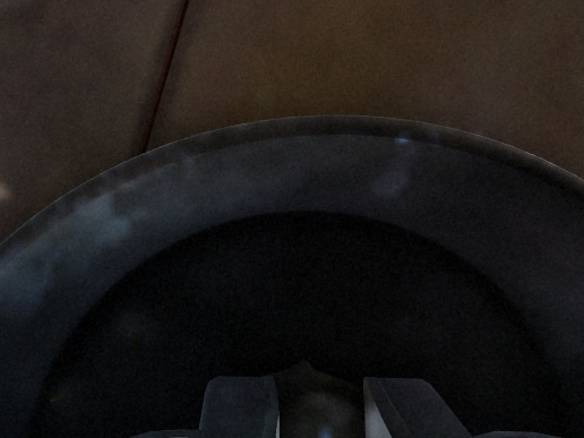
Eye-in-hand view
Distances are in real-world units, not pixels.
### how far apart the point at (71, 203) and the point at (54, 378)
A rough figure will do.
approximately 4 centimetres

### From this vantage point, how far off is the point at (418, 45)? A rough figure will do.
approximately 16 centimetres

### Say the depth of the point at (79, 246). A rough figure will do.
approximately 13 centimetres

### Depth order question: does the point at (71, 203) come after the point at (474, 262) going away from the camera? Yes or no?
no

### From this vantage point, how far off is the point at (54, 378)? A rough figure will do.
approximately 15 centimetres

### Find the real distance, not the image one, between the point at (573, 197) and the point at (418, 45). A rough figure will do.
approximately 4 centimetres

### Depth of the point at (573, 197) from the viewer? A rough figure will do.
approximately 12 centimetres

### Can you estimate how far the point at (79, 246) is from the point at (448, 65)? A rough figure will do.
approximately 5 centimetres

